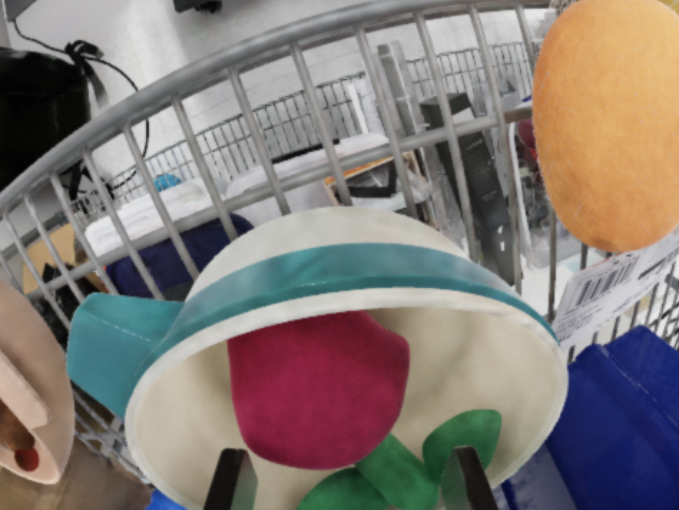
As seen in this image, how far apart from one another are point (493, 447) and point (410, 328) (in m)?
0.057

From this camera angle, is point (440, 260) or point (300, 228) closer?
point (440, 260)

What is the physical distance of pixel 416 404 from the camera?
14.7cm

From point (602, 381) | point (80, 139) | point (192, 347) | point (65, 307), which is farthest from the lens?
point (65, 307)

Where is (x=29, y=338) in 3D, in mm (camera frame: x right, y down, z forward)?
(-122, 34, 89)

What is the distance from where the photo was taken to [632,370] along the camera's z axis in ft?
0.400

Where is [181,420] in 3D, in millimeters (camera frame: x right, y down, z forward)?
(-56, 59, 99)

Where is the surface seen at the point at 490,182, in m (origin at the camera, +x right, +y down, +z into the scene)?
(0.296, -0.140, 0.599)

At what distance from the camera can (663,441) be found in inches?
3.13

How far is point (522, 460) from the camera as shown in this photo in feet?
0.293

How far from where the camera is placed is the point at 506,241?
666 millimetres

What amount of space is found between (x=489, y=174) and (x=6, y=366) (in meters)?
0.686

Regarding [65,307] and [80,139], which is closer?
[80,139]

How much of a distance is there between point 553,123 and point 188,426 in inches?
5.90

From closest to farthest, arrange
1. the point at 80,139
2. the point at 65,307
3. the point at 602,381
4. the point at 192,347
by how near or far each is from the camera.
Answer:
1. the point at 192,347
2. the point at 80,139
3. the point at 602,381
4. the point at 65,307

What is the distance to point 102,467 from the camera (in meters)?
0.162

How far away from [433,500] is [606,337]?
142.6cm

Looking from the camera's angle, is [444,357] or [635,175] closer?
[635,175]

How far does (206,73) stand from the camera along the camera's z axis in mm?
81

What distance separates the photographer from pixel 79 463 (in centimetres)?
14.8

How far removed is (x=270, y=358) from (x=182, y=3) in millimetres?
783

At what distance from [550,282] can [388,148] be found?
99mm

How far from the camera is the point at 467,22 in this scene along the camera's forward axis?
680 millimetres
